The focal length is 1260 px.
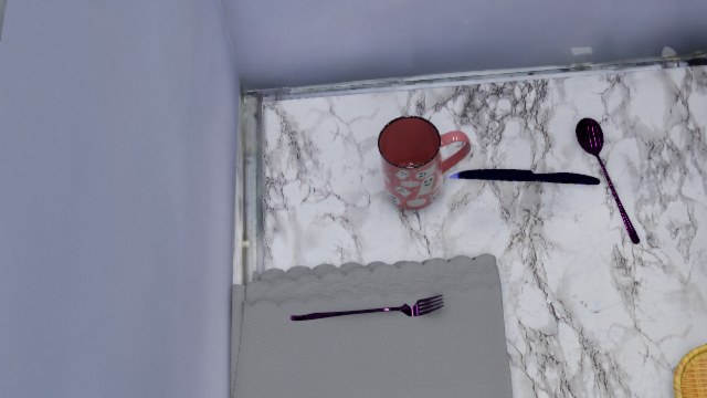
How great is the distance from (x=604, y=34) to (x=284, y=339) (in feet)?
2.253

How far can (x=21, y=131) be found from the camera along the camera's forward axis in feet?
2.942

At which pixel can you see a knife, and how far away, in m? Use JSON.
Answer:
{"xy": [515, 176], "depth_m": 1.849}

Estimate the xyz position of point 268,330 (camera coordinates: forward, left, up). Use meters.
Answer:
(1.750, 0.117, -0.181)

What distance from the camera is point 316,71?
199.2 centimetres

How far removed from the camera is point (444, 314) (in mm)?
1743

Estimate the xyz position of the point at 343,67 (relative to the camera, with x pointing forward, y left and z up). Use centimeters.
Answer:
(198.9, 1.7, 20.6)

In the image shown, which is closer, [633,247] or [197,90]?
[197,90]

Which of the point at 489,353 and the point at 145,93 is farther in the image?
the point at 489,353

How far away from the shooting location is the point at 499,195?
1838mm

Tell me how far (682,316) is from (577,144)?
1.012ft

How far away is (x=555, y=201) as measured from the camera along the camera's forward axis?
1.824 m

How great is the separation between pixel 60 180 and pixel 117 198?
0.172 meters

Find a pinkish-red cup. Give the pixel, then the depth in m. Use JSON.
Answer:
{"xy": [403, 175], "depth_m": 1.751}

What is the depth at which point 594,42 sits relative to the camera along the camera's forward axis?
195.8 centimetres

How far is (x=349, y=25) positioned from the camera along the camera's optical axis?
1.898 meters

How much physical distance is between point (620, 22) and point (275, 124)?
0.547 meters

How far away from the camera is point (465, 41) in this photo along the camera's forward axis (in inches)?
76.58

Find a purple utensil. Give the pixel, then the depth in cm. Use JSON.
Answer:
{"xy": [593, 138], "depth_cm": 186.8}

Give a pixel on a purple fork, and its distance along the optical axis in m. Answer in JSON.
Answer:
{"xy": [411, 312], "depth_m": 1.748}

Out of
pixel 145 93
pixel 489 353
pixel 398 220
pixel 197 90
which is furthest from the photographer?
pixel 398 220
